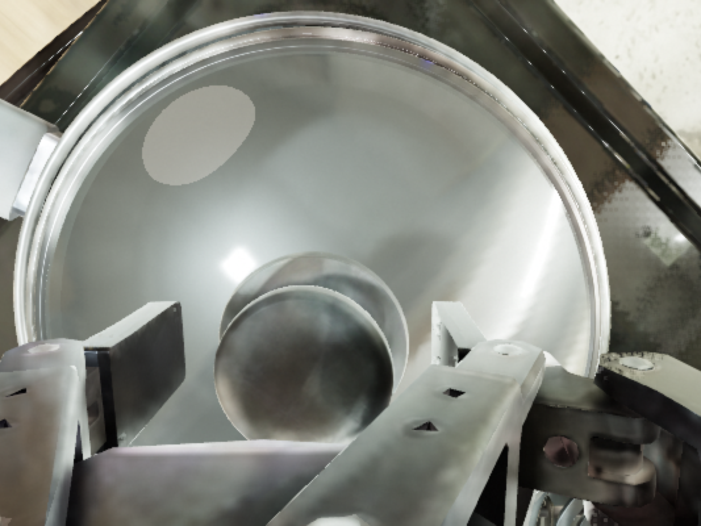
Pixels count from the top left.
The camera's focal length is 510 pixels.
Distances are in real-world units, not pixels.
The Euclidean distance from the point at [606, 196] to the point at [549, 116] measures 5.1 centimetres.
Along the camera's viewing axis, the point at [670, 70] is 29.6 centimetres out.
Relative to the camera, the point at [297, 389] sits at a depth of 12.3 centimetres.
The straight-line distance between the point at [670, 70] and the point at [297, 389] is 30.2 centimetres.
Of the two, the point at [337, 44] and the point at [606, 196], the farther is the point at [606, 196].
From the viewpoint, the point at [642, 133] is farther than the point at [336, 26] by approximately 8.5 centimetres.
